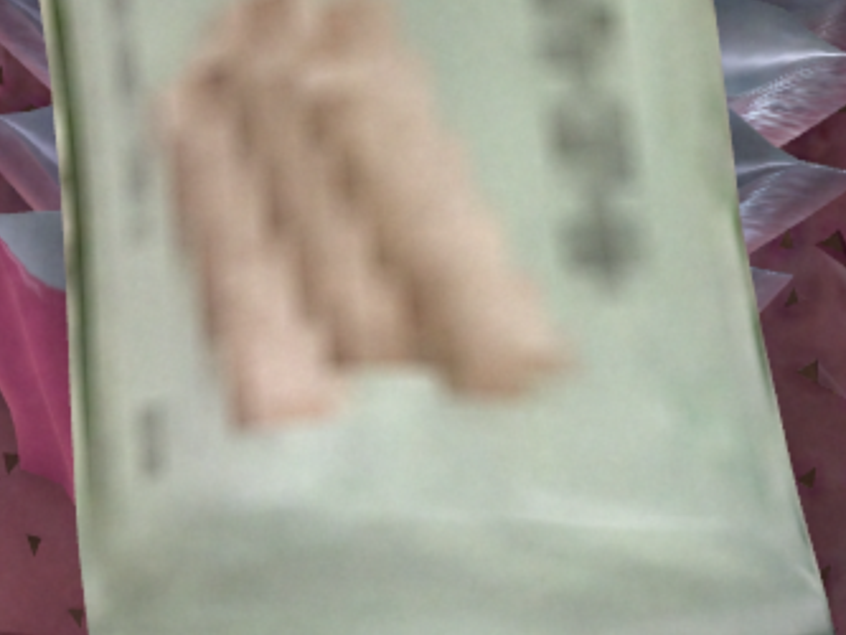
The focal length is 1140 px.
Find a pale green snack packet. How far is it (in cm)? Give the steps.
Pixel: (448, 3)
Edge pixels: (63, 237), (736, 175)
Size in the image = √((736 − 63)² + (237 − 175)²) = 676 px
True size ≈ 5.5 cm
Depth = focal length × true size / size in the image = 1140 × 5.5 / 676 = 9.3 cm
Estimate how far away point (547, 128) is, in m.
0.088
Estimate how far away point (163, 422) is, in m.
0.091
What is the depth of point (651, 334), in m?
0.088
